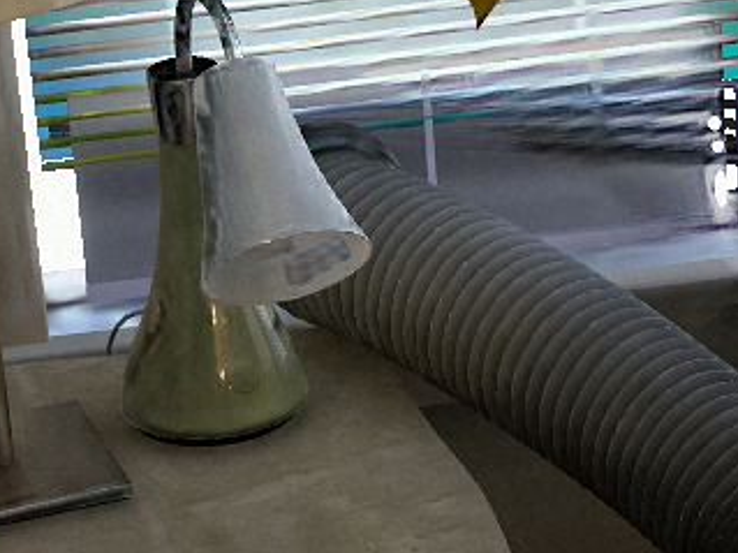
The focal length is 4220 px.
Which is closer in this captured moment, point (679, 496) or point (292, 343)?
point (679, 496)

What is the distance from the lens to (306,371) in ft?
10.127

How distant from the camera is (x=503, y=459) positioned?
11.281 ft

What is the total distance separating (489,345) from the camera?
2940 millimetres

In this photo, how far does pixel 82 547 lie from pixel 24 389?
0.858 ft

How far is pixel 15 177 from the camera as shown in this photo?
127.87 inches

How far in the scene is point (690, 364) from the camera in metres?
2.866

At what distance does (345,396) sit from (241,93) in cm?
34.8

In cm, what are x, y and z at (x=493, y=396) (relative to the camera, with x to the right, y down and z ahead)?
(8.7, 8.4, 295.1)

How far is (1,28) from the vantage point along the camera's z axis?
3.201 metres

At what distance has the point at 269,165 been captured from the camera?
2742mm

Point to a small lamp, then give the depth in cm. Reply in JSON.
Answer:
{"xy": [216, 170], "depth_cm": 275.5}

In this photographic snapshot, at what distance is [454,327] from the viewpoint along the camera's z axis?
296.4 cm

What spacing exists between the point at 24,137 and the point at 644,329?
58.0 centimetres

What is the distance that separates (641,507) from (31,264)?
25.41 inches

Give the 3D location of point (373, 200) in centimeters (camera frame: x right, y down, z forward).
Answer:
(0.3, -5.5, 305.6)

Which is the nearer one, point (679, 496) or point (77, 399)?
point (679, 496)

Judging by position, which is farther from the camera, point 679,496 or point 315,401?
point 315,401
